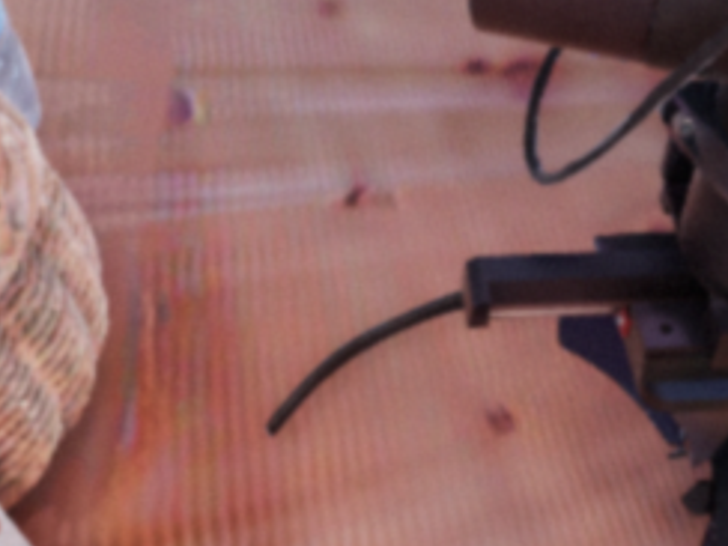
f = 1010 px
Give me the range from the camera to the spot at pixel (207, 323). Report lengths in millimeters.
=> About 454 mm.
Give me the range from the camera to the spot at pixel (108, 129). Report lengths in millimeters.
=> About 556 mm.
Give me the range from the camera to the spot at pixel (487, 538). Report lengths in millimeters.
=> About 370 mm.
